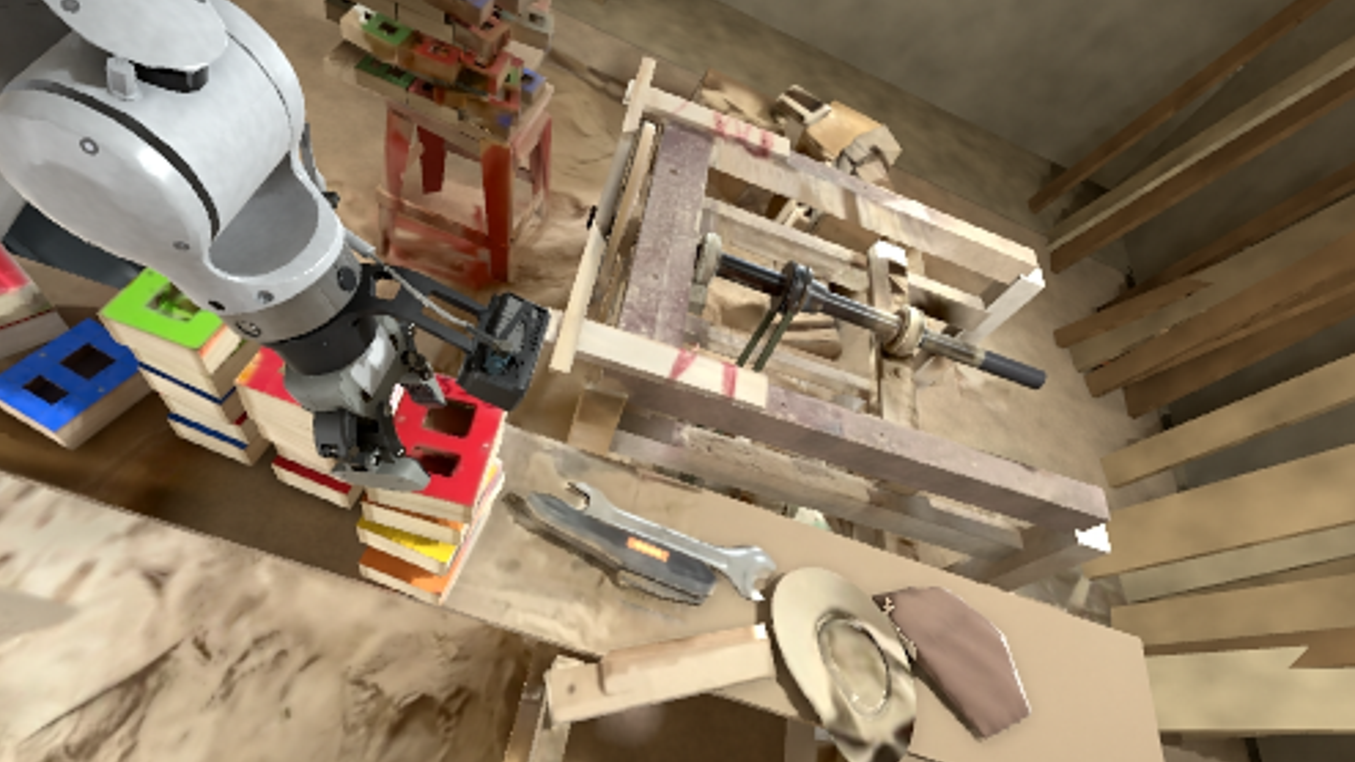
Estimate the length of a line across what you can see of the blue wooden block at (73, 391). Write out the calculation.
True size ~ 9.6 cm
Edges: (41, 348), (101, 428)
Apparent size = sqrt((101 - 41)**2 + (428 - 348)**2) = 100 px
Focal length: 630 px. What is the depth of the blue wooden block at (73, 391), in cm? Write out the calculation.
Distance from the camera = focal length * true size / apparent size = 630 * 9.6 / 100 = 60.5 cm
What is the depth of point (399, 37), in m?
1.292
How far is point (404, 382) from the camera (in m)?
0.459
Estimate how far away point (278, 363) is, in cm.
54.2
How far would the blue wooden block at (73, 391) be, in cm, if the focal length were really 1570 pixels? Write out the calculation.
Distance from the camera = focal length * true size / apparent size = 1570 * 9.6 / 100 = 150.7 cm
